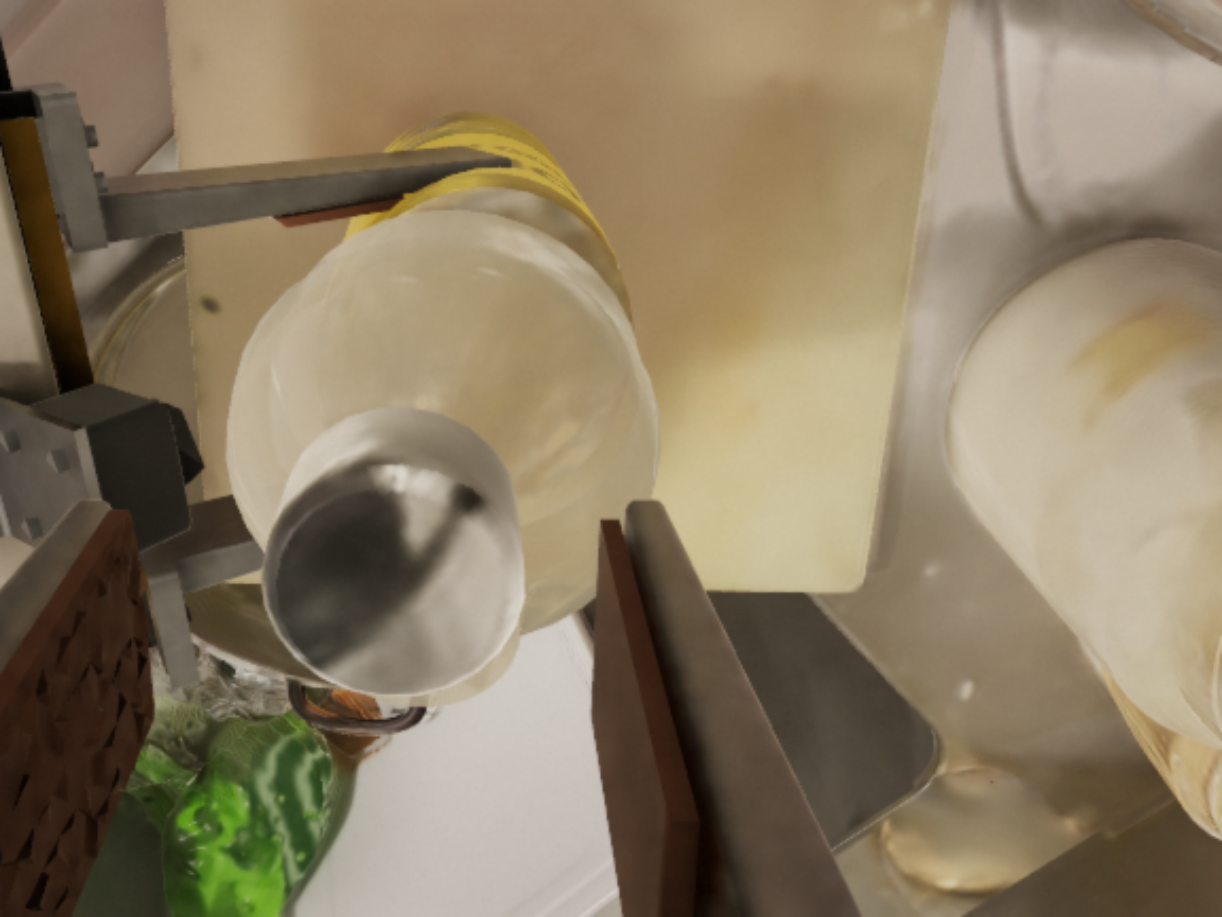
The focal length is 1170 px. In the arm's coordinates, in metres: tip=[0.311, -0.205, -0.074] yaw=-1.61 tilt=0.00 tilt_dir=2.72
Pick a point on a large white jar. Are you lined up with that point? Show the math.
Large white jar: pixel (1178, 457)
Going straight down, the gripper lands at: (375, 590)
Offset right in the image ≈ 0.177 m
Offset up in the image ≈ -0.043 m (measured parallel to the ground, though from here the point appears above the landing spot)
Image right, in the arm's axes = (cos(yaw), sin(yaw)) = (cos(-1.61), sin(-1.61)) = (-0.039, -0.999)
Image up, in the arm's axes = (-sin(yaw), cos(yaw)) = (0.999, -0.039)
Move = offset right × image right + offset up × image up = 0.177 × (-0.039, -0.999) + (-0.043) × (0.999, -0.039) = (-0.050, -0.175) m
New position = tip + move = (0.311, -0.205) + (-0.050, -0.175) = (0.261, -0.380) m
Distance to move = √((-0.050)² + (-0.175)²) = 0.182 m
Lined up (within 0.02 m)? 0.182 ≥ 0.02, so no
